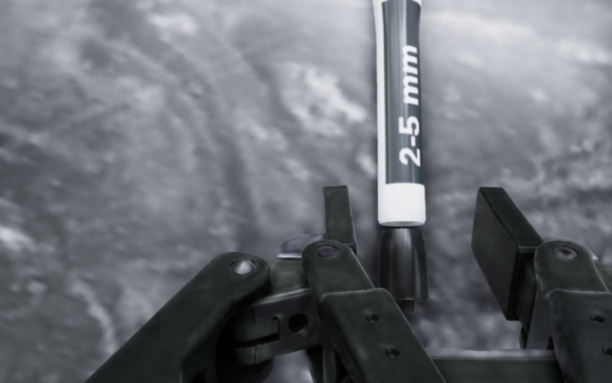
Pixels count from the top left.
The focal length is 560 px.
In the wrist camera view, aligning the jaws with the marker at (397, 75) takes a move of 0.2 cm left and 3.5 cm up.
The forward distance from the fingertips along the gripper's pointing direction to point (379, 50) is 4.0 cm.
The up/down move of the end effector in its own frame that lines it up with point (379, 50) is 4.1 cm up.
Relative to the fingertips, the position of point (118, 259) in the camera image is lower.
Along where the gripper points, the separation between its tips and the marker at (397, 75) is 3.0 cm.
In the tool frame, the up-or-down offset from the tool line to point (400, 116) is 2.3 cm up.
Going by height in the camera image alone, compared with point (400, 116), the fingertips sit lower.
